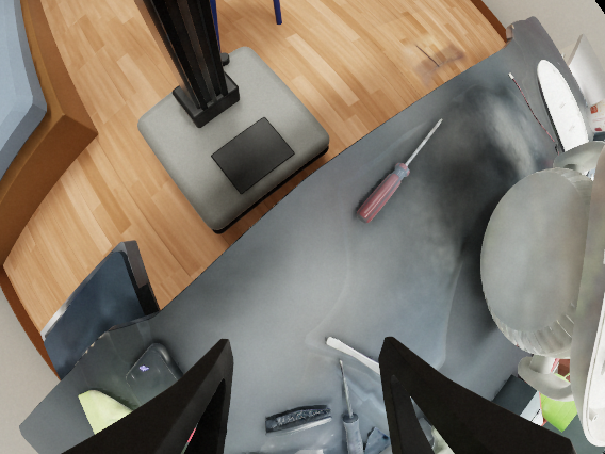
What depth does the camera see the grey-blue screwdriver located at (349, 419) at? 20.6 centimeters
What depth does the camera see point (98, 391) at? 17.0 centimeters
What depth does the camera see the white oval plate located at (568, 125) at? 28.0 centimeters
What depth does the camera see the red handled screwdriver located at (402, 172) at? 20.8 centimeters
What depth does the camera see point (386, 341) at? 8.8 centimeters
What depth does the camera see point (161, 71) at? 85.7 centimeters
